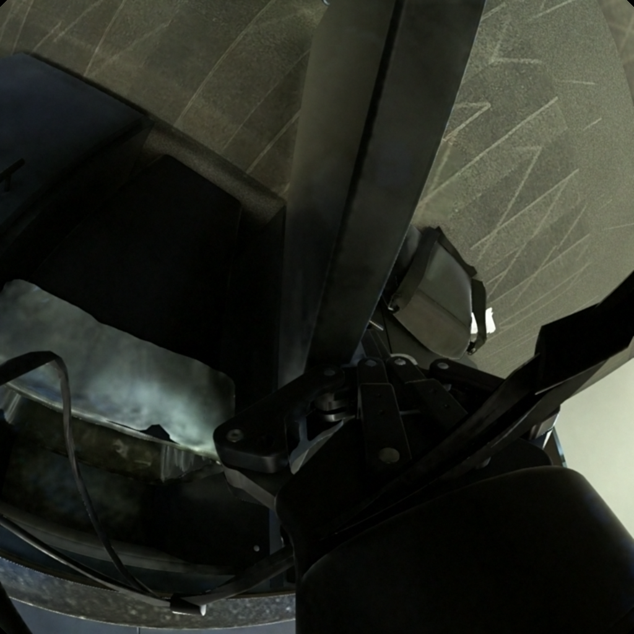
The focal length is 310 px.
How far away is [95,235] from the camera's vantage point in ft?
1.25

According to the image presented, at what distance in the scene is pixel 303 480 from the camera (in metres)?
0.07

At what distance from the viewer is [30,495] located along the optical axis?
0.41m

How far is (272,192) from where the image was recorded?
767mm

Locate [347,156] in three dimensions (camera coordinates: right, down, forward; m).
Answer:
(0.009, -0.046, 0.080)

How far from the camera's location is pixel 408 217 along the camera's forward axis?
0.265ft

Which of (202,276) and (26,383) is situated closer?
(26,383)

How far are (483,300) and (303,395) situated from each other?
1.03 metres

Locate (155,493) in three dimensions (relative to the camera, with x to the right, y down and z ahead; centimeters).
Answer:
(-45.1, 49.0, 67.0)

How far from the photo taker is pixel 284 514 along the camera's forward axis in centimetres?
6.1

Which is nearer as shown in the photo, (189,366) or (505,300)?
(189,366)

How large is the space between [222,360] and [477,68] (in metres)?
0.92

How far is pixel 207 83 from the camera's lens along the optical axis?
0.53 metres

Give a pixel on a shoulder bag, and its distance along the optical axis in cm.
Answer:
(418, 278), 75.4 cm

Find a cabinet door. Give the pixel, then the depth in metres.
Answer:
(351, 86), 0.077 metres

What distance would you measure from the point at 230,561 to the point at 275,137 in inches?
33.37

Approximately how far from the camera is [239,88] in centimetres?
54.6

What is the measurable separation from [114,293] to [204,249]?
0.23m

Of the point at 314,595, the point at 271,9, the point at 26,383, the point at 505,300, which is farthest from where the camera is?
the point at 505,300
